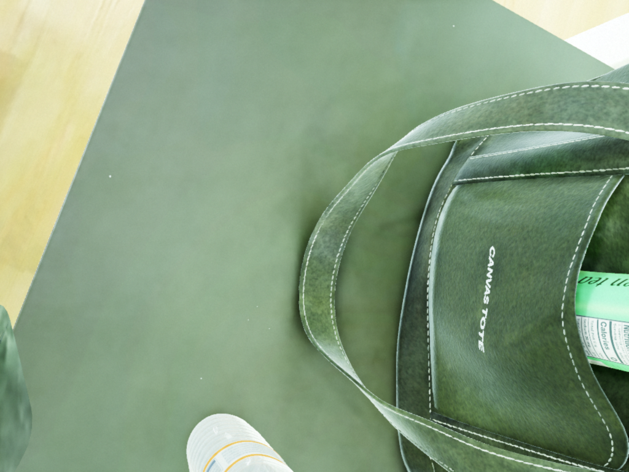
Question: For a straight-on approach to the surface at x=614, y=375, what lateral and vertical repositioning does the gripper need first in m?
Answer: 0.202 metres right / 0.233 metres down.

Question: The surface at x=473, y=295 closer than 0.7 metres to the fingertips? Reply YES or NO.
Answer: YES.

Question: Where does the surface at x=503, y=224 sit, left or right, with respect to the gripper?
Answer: Right.

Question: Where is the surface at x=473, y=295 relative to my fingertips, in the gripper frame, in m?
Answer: 0.118 metres right / 0.211 metres down / 0.361 metres forward.

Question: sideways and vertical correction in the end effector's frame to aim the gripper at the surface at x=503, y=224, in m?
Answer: 0.136 metres right / 0.154 metres down.

